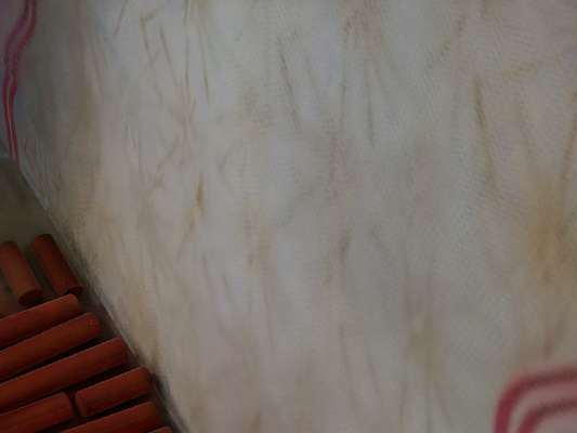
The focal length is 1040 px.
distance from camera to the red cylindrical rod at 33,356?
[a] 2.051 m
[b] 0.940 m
[b] 0.940 m

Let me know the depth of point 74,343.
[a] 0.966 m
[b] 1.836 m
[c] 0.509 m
[a] 0.966 m

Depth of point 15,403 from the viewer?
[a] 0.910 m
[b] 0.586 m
[a] 0.910 m

